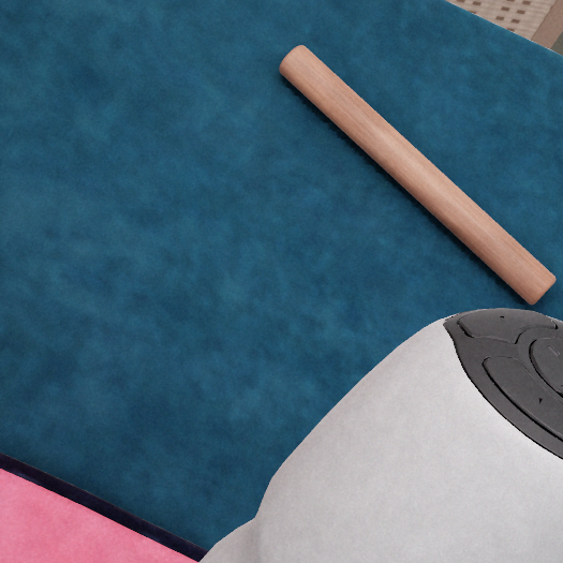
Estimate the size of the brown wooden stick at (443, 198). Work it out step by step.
Actual size ≈ 23.4 cm
Endpoints: (286, 54), (544, 292)
Size in pixels = √((544 − 286)² + (292 − 54)²) = 351 px
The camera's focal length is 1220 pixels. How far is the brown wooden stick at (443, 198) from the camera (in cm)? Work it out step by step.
Distance from the camera = focal length × actual size / size in pixels = 1220 × 23.4 / 351 = 81.3 cm
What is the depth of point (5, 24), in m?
0.785
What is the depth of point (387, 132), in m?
0.810
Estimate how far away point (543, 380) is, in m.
0.305
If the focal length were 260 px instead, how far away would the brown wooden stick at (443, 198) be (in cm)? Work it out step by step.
Distance from the camera = focal length × actual size / size in pixels = 260 × 23.4 / 351 = 17.3 cm
